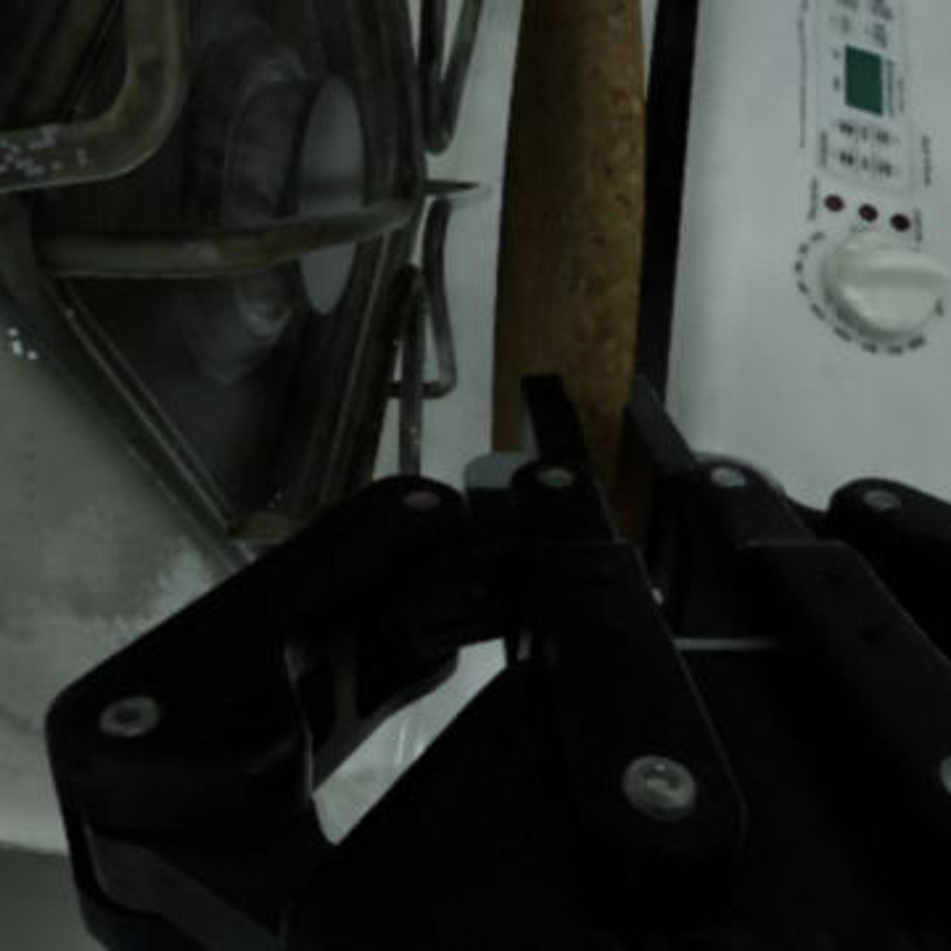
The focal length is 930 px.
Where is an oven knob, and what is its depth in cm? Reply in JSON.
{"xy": [865, 291], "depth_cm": 41.2}
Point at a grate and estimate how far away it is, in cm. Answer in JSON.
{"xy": [268, 246], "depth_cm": 14.9}
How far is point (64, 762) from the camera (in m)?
0.08
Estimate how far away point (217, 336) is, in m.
0.26
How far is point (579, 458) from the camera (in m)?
0.13
